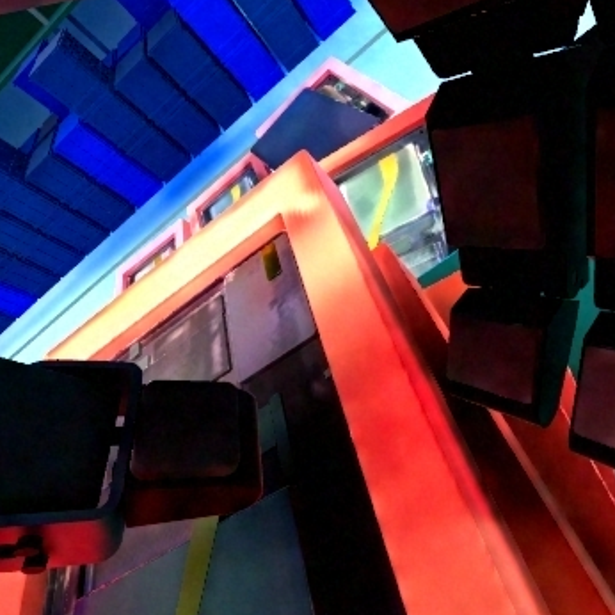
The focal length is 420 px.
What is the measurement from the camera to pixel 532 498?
12.4 centimetres

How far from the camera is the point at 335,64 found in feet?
2.628

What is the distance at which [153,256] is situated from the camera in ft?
3.248

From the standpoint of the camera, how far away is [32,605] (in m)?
0.198

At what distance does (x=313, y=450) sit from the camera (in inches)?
5.95

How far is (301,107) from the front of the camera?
79.0 centimetres

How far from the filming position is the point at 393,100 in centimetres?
64.8

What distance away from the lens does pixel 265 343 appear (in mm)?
185

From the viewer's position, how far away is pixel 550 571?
0.377 feet
